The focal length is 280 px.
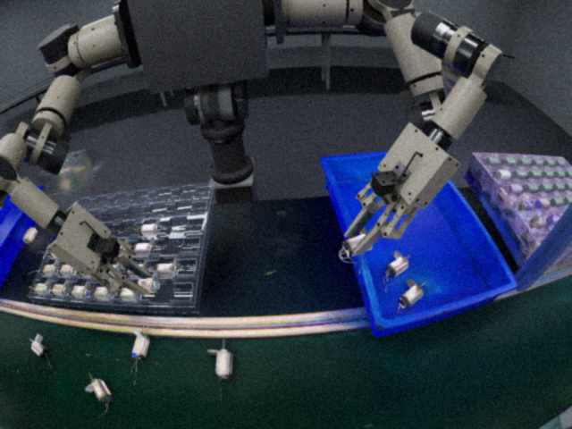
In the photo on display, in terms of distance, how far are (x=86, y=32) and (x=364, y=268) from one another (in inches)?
32.00

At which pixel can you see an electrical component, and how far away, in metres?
(346, 250), 0.432 metres

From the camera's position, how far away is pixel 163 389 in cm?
38.9

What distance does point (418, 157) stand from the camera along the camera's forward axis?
325 mm

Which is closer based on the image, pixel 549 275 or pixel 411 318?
pixel 411 318

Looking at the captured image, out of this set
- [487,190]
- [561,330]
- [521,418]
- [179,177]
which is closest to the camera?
[521,418]

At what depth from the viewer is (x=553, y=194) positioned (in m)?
0.536

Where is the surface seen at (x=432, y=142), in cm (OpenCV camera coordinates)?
(18.0, -8.9, 30.9)

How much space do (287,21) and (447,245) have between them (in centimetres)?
59.8

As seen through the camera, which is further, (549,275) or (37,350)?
(549,275)

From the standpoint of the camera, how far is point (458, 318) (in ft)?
1.459

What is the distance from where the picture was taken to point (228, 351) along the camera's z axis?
44.1cm

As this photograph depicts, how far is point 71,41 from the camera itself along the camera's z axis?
0.471 m

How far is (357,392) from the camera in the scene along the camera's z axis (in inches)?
14.93

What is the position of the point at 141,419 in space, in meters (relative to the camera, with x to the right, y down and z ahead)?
(-0.244, 0.347, 0.346)

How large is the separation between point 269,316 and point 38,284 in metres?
0.582

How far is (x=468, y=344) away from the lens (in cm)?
40.6

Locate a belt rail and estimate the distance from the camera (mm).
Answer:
(168, 330), 460 mm

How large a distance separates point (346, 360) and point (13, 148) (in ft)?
2.257
